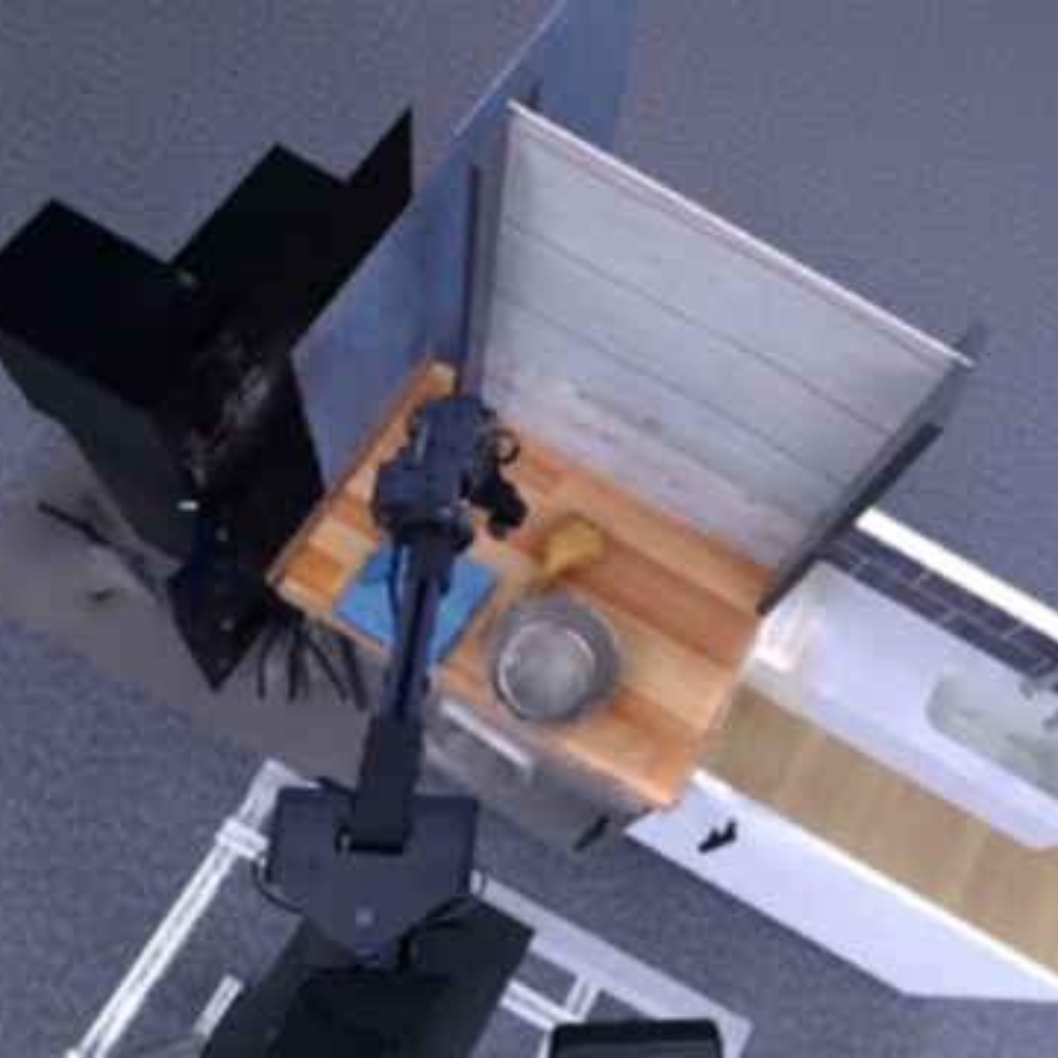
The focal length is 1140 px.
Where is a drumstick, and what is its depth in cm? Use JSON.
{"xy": [583, 548], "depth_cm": 104.4}
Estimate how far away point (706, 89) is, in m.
2.08
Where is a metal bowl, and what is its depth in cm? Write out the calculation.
Location: (568, 645)
Edges: (482, 661), (619, 661)
Span in the image = 619 - 482 = 137 px
Real span ≈ 11.9 cm
Distance = focal length * real span / span in the image = 1140 * 11.9 / 137 = 99.0 cm
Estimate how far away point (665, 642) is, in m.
1.06
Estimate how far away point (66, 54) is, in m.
1.85
